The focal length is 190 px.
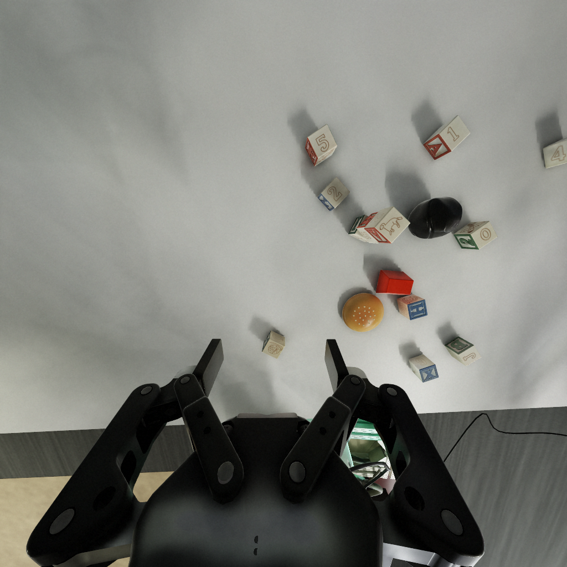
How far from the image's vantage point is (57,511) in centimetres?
6.2

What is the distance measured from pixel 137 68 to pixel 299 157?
0.824 ft

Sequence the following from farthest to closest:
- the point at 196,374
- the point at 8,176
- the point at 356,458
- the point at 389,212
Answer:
1. the point at 356,458
2. the point at 8,176
3. the point at 389,212
4. the point at 196,374

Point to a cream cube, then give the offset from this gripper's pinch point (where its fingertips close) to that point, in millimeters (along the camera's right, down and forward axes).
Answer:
(468,239), offset (291, -117, 119)

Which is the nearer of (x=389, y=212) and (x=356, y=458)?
(x=389, y=212)

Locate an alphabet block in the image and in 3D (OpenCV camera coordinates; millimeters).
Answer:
[413, 310], at (213, 44, 308)

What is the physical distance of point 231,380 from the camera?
37.6cm

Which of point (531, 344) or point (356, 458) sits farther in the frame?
point (356, 458)

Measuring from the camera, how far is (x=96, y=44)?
25.4 cm

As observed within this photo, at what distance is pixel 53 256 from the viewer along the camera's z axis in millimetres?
321

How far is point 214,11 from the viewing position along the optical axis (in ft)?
0.806

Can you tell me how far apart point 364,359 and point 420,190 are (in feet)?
1.001

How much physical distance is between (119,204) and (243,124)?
0.760ft

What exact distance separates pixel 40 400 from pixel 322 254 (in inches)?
25.34

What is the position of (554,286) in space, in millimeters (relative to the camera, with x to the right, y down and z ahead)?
(472, 5, 328)

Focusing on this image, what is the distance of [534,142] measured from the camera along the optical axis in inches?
10.93

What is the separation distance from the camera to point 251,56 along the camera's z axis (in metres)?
0.256

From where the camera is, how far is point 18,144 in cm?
28.2

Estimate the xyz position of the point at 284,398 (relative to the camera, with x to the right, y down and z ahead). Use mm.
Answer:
(3, 237, 386)
